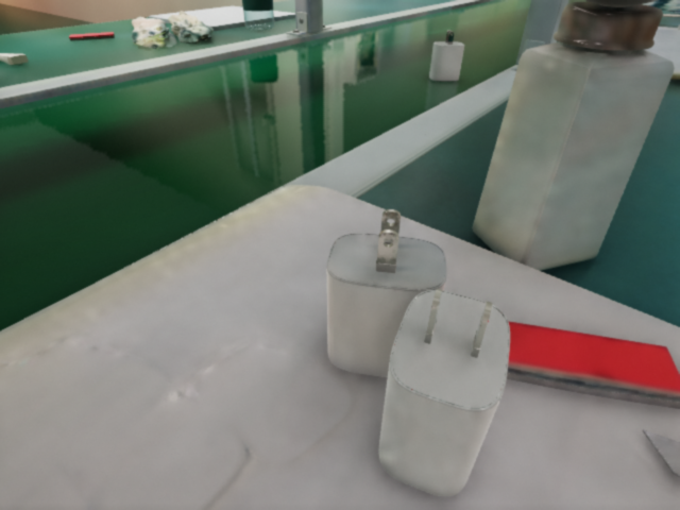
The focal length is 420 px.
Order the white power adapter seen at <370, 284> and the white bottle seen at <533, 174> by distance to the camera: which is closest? the white power adapter
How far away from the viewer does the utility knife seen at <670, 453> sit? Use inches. 5.3 inches
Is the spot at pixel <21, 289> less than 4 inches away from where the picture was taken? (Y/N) N
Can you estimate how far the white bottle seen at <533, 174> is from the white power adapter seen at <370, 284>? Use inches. 4.8 inches
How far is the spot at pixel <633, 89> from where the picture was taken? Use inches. 7.1 inches
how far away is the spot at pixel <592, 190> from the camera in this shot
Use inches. 8.2 inches
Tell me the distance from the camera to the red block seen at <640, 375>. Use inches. 6.1 inches
